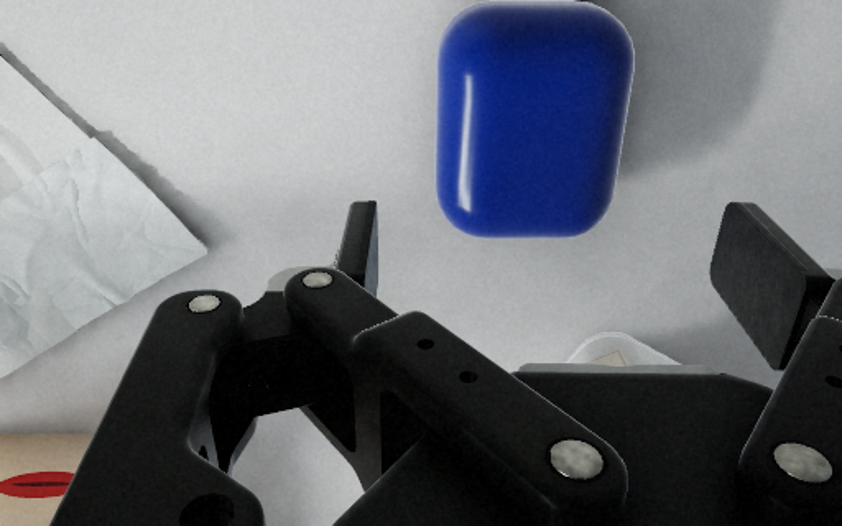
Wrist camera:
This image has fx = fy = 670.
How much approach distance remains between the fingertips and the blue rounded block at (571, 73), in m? 0.070 m.
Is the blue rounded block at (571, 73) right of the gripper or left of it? Right.
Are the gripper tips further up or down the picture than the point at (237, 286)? Up.
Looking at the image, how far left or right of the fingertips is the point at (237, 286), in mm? 119 mm to the left.
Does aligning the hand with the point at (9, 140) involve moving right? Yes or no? No.
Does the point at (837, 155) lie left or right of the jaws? Right.
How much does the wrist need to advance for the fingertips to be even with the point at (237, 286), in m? 0.119 m.
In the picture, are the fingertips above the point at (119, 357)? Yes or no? Yes.
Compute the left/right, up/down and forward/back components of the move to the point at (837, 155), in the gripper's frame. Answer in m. 0.150 m to the right, 0.029 m down, 0.123 m forward.
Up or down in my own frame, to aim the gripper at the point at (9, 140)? Down.
